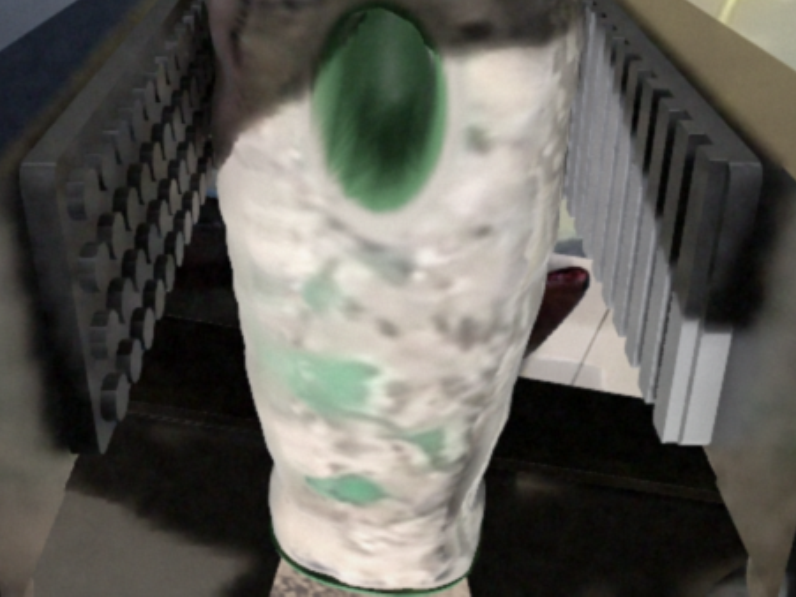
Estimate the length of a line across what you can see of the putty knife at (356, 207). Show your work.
True span ≈ 3.5 cm
Edges: (221, 207), (559, 207)
Span in pixels = 559 − 221 = 338 px
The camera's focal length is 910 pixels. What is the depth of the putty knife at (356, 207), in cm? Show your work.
Depth = focal length × true span ÷ span in pixels = 910 × 3.5 ÷ 338 = 9.4 cm
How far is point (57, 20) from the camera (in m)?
0.075
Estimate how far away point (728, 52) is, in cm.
7.0
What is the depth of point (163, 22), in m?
0.079
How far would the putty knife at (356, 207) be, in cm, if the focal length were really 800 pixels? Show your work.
Depth = focal length × true span ÷ span in pixels = 800 × 3.5 ÷ 338 = 8.3 cm
